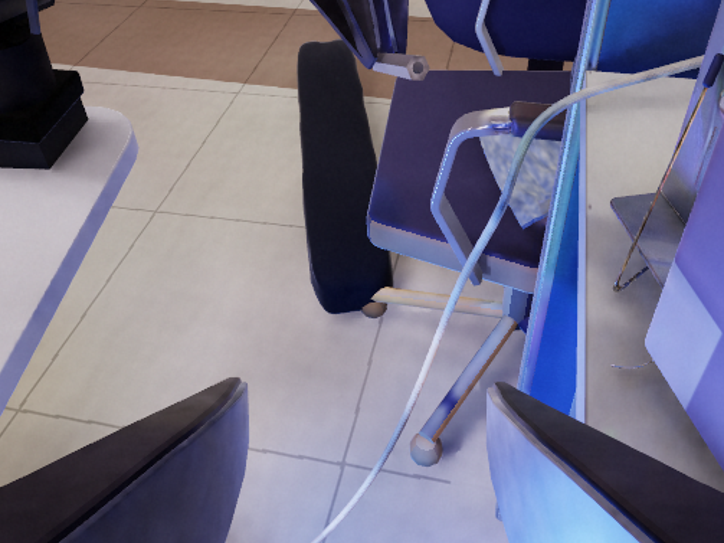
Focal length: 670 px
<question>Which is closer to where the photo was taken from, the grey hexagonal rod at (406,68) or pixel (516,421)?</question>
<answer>pixel (516,421)</answer>
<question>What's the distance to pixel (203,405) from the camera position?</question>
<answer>3.6 inches</answer>
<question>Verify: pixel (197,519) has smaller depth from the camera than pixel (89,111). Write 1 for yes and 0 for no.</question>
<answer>1</answer>
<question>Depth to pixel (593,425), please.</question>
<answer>11.3 inches</answer>
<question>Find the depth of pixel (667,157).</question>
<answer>16.3 inches</answer>
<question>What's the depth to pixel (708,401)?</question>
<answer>9.6 inches</answer>
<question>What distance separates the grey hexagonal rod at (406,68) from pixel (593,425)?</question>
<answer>7.8 inches</answer>
